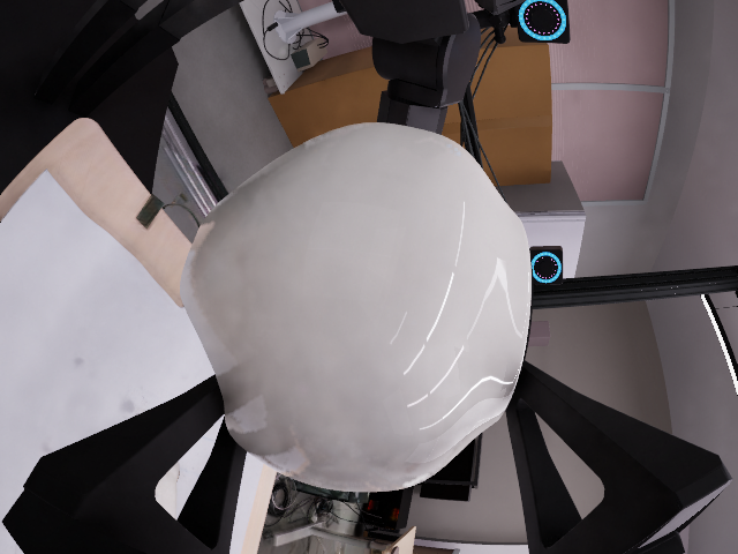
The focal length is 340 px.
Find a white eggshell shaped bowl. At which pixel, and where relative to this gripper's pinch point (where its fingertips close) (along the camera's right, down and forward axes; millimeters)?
(391, 276), offset (1, -32, -45)

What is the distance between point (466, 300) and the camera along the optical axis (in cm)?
6.6

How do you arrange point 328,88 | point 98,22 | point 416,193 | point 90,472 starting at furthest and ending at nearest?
point 328,88, point 98,22, point 416,193, point 90,472

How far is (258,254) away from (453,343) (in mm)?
43

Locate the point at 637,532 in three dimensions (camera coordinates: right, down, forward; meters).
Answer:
(0.048, 0.046, 0.034)

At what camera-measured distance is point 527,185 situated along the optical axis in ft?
5.537

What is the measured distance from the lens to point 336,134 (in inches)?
3.29

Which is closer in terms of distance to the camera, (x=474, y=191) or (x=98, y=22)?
(x=474, y=191)

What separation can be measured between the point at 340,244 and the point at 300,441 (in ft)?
0.143

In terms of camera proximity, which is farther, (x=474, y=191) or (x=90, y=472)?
(x=474, y=191)

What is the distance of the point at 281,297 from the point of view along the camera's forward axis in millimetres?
63

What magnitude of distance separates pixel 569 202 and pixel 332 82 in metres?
1.323

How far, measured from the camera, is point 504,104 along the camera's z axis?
1.357 meters

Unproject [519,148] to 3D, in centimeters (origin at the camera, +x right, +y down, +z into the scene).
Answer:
(76.9, -65.7, 152.6)

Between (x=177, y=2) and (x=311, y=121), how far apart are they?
136.6cm

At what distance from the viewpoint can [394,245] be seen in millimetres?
64

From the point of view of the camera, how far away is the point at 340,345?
6.1 cm

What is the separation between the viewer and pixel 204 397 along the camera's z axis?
0.244 ft
